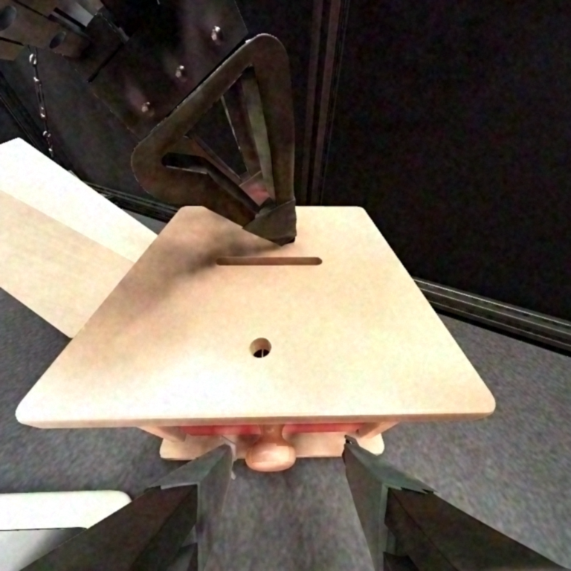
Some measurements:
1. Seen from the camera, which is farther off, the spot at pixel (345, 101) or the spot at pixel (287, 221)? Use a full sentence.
Comparing the spot at pixel (345, 101) with the spot at pixel (287, 221), the object at greater depth is the spot at pixel (345, 101).
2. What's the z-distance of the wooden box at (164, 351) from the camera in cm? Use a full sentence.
The distance from the camera to the wooden box at (164, 351) comes out to 7.4 centimeters.
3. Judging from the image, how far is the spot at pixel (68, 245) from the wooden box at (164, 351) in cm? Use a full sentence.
The straight-line distance between the spot at pixel (68, 245) and the wooden box at (164, 351) is 15.1 centimeters.
